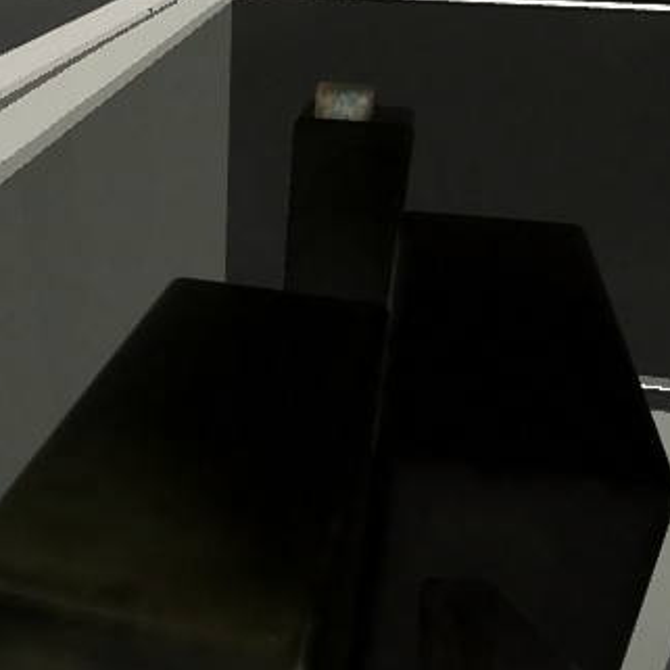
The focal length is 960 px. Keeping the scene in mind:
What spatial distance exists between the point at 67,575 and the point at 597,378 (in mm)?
89

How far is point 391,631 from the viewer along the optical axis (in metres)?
0.15

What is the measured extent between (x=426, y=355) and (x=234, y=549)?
57mm

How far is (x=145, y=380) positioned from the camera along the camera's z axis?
143 mm

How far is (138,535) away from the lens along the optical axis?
4.37 inches

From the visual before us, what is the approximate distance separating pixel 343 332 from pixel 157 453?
0.156 ft

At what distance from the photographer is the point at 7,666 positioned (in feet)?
0.35

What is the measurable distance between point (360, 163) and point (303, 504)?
16.9 centimetres

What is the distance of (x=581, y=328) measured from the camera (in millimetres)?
170

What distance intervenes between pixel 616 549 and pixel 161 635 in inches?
2.62

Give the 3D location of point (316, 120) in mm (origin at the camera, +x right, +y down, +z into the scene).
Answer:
(-6, -59, 271)

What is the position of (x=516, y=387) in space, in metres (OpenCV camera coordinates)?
(0.027, 0.008, 0.150)

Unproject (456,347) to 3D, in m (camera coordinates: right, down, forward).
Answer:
(0.019, 0.002, 0.160)

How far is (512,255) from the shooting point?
198mm

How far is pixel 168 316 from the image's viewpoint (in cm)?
16.3

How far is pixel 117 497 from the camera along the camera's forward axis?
4.61 inches

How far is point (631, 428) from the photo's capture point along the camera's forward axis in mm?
142
